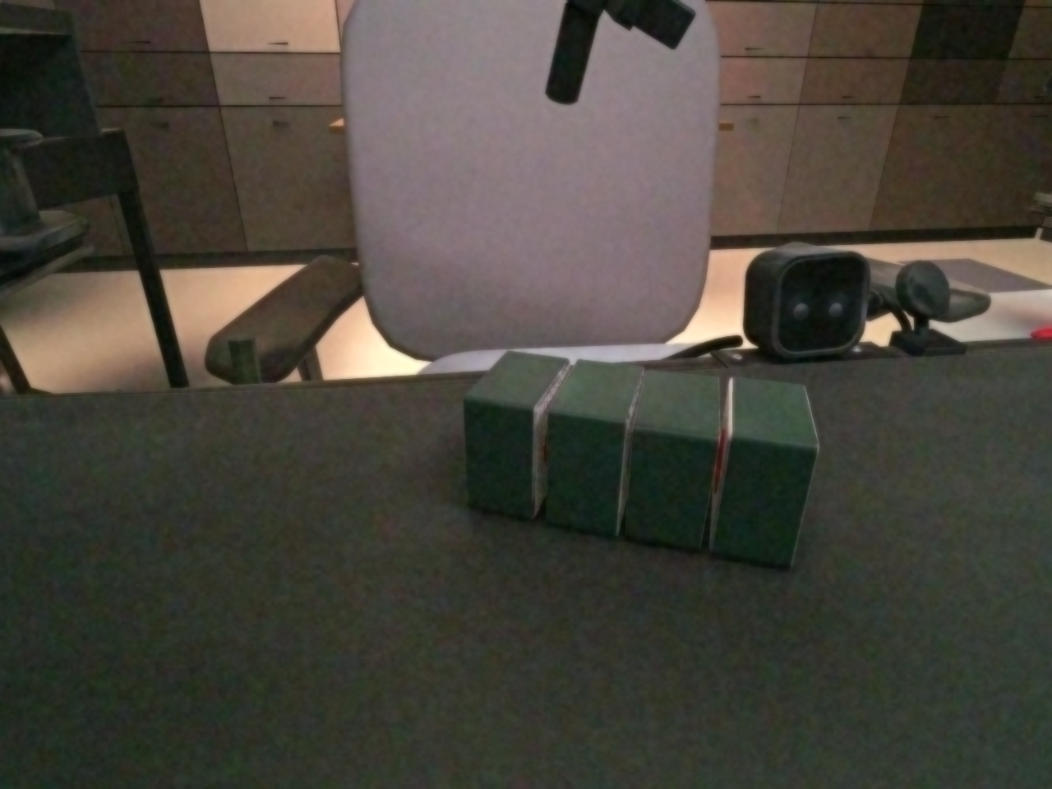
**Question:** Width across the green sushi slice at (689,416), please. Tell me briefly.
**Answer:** Width-wise, the green sushi slice at (689,416) comes in at 2.1 cm.

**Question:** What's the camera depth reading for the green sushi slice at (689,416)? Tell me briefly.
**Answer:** The distance between the lens and the green sushi slice at (689,416) is 16.4 cm.

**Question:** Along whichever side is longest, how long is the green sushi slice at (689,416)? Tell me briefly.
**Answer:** Along its longest axis, the green sushi slice at (689,416) measures 4.9 cm.

